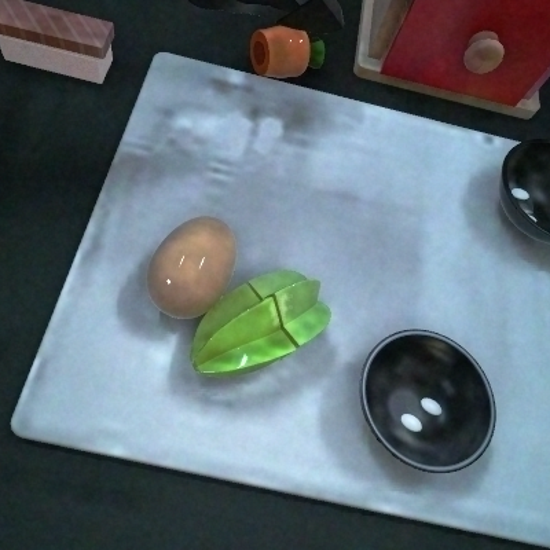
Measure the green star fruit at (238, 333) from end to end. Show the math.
Physical size: about 7.5 cm
Opposite edges: (190, 360), (320, 289)
Size in pixels = sqrt((320 - 190)^2 + (360 - 289)^2) = 148 px
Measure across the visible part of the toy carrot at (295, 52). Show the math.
Physical size: about 5.4 cm
Opposite edges: (250, 52), (324, 52)
Size in pixels = 324 - 250 = 74 px
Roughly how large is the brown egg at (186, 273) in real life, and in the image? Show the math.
Physical size: about 5.6 cm
Opposite edges: (155, 305), (230, 230)
Size in pixels = sqrt((230 - 155)^2 + (305 - 230)^2) = 106 px
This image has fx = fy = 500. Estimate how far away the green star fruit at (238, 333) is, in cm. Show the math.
Distance from the camera = focal length * physical size / size in pixels = 500 * 7.5 / 148 = 25.3 cm
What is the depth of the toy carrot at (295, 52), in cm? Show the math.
Distance from the camera = focal length * physical size / size in pixels = 500 * 5.4 / 74 = 36.5 cm
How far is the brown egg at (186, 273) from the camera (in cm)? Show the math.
Distance from the camera = focal length * physical size / size in pixels = 500 * 5.6 / 106 = 26.4 cm
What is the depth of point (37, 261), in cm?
28.7
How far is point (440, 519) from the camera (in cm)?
25.2
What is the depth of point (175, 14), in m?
0.391
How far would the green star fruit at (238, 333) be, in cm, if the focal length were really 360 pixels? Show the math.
Distance from the camera = focal length * physical size / size in pixels = 360 * 7.5 / 148 = 18.2 cm
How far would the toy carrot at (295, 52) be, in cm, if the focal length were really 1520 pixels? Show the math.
Distance from the camera = focal length * physical size / size in pixels = 1520 * 5.4 / 74 = 110.9 cm
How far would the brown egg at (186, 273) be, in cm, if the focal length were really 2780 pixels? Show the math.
Distance from the camera = focal length * physical size / size in pixels = 2780 * 5.6 / 106 = 146.9 cm
